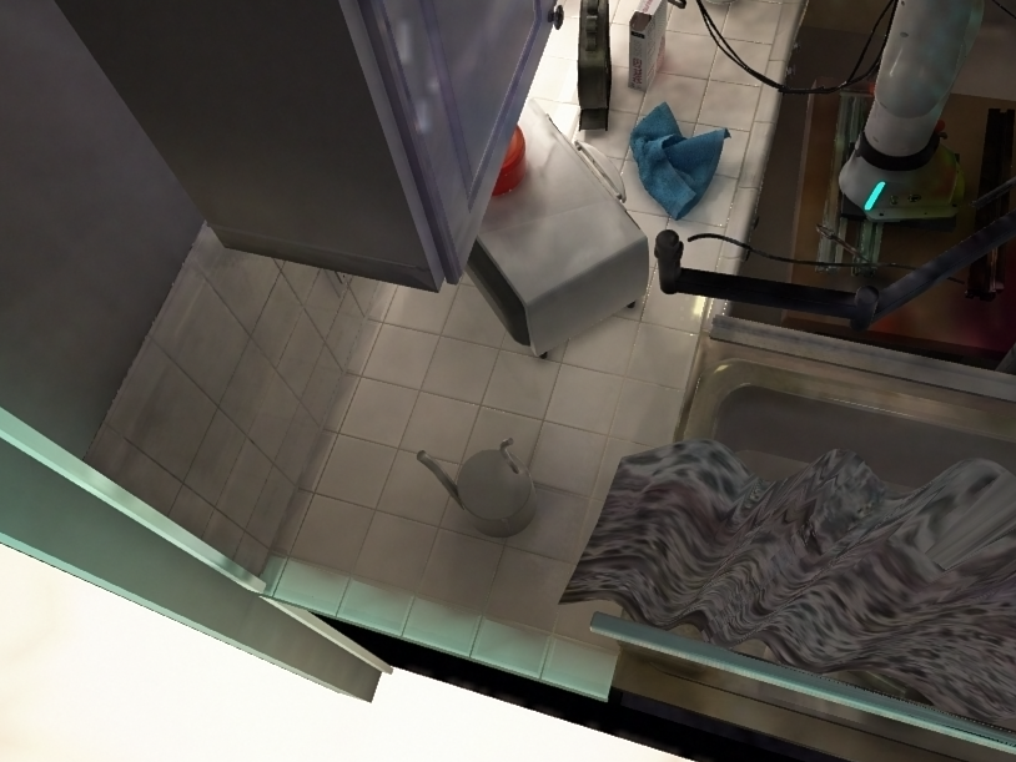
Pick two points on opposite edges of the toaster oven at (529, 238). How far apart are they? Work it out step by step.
Physical size ≈ 29.2 cm
Opposite edges: (471, 279), (620, 175)
Apparent size = √((620 − 471)² + (279 − 175)²) = 182 px
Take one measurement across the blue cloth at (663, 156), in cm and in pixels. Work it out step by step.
Physical size ≈ 16.5 cm
Opposite edges: (630, 142), (712, 179)
Apparent size = √((712 − 630)² + (179 − 142)²) = 90 px
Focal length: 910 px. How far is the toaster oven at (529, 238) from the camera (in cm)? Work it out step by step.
Distance from the camera = focal length × physical size / apparent size = 910 × 29.2 / 182 = 146.0 cm
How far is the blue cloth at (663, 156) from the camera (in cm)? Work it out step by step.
Distance from the camera = focal length × physical size / apparent size = 910 × 16.5 / 90 = 166.8 cm
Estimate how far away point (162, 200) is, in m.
1.031
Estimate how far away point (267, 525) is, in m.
1.458
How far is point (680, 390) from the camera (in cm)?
152.4
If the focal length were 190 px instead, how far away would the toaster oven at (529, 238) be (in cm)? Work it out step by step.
Distance from the camera = focal length × physical size / apparent size = 190 × 29.2 / 182 = 30.5 cm
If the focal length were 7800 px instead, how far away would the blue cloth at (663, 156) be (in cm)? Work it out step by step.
Distance from the camera = focal length × physical size / apparent size = 7800 × 16.5 / 90 = 1430.0 cm
